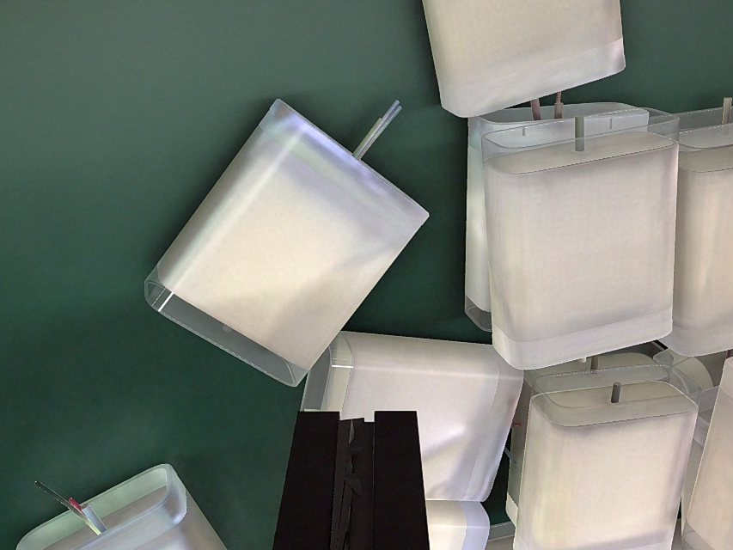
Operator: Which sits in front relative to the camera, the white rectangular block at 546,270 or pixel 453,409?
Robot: the white rectangular block at 546,270
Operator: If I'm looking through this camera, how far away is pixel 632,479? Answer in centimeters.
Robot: 20 cm
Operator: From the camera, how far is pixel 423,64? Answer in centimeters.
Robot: 18 cm
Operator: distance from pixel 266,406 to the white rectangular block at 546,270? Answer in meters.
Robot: 0.08 m
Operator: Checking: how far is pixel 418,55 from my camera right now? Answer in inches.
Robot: 7 in
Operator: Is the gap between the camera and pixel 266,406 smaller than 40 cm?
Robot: yep
